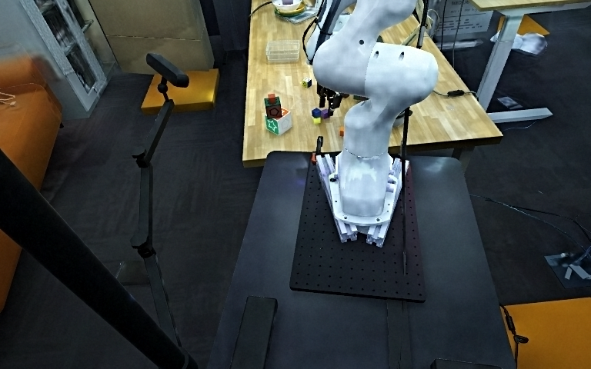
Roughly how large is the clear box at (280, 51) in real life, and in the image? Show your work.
Physical size ≈ 15.7 cm
Opposite edges: (265, 51), (299, 51)
Size in the image = 299 - 265 = 34 px
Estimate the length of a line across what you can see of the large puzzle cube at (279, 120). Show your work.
Physical size ≈ 9.6 cm
Opposite edges: (266, 123), (291, 119)
Size in the image = √((291 - 266)² + (123 - 119)²) = 25 px
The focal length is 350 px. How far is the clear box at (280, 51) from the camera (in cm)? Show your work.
Depth = focal length × physical size / size in the image = 350 × 15.7 / 34 = 161.6 cm
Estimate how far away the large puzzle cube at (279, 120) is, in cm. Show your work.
Depth = focal length × physical size / size in the image = 350 × 9.6 / 25 = 134.4 cm
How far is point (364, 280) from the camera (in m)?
0.81
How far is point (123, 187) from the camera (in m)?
2.23
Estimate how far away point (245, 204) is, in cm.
205.9
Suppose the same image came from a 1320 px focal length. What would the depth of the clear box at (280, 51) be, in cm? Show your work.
Depth = focal length × physical size / size in the image = 1320 × 15.7 / 34 = 609.5 cm
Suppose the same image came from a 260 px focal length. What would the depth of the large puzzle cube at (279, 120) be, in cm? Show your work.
Depth = focal length × physical size / size in the image = 260 × 9.6 / 25 = 99.8 cm
